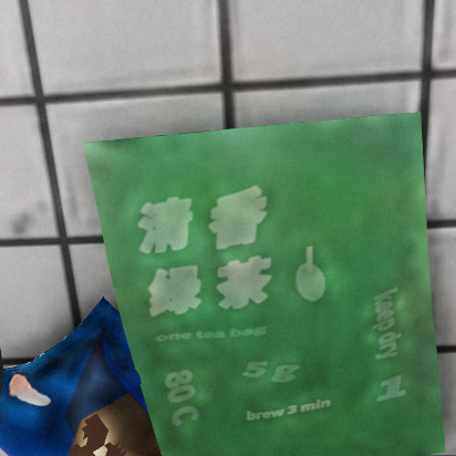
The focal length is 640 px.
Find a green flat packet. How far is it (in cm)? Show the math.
Location: (329, 236)
Opposite edges: (120, 317), (430, 289)
Apparent size = sqrt((430 - 120)^2 + (317 - 289)^2) = 311 px
True size: about 7.9 cm
Distance = focal length * true size / apparent size = 640 * 7.9 / 311 = 16.3 cm
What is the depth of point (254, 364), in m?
0.161
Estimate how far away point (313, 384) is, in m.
0.164
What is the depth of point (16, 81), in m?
0.155
